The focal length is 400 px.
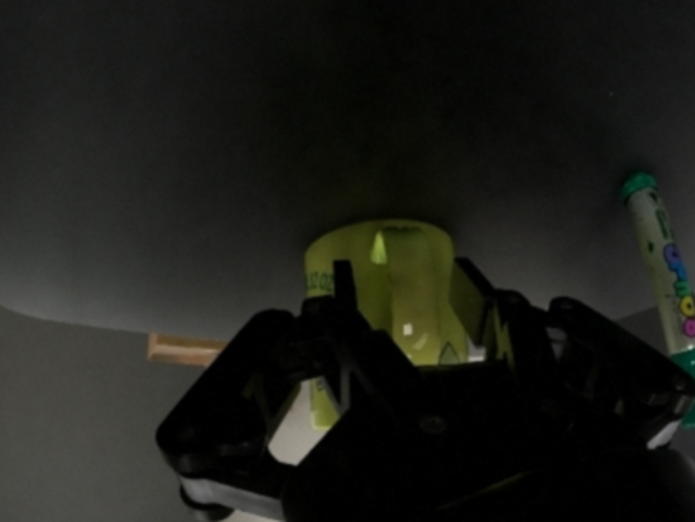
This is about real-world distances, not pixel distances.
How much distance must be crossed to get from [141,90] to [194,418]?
0.319 ft

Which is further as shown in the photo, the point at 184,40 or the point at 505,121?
the point at 505,121

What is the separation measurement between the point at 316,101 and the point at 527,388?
101mm

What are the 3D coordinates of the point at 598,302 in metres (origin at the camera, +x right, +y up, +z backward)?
(0.269, -0.040, -0.371)

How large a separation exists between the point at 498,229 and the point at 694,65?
0.135m

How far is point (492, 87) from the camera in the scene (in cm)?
11.7

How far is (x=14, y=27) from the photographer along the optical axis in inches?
2.78

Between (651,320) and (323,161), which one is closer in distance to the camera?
(323,161)

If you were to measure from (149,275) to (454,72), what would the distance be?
0.704ft

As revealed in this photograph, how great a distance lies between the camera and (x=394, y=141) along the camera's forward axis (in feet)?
0.466

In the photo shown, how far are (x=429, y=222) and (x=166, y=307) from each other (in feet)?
0.713

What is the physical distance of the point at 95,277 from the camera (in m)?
0.232

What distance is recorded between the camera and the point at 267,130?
13.1 centimetres

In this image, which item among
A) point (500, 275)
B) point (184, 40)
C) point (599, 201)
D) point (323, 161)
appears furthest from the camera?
point (500, 275)

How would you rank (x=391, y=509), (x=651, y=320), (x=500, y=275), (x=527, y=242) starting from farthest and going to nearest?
(x=651, y=320) > (x=500, y=275) > (x=527, y=242) > (x=391, y=509)

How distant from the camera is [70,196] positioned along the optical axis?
14.8 centimetres

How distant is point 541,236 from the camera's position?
22.0 centimetres

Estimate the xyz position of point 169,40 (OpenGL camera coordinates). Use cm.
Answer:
(-4.8, 6.1, -9.1)

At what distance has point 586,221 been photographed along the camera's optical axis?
0.669 ft

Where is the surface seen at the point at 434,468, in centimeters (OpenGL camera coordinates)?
(1.7, -3.8, -6.6)

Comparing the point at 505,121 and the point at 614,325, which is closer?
the point at 614,325

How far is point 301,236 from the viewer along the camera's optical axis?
0.674 ft
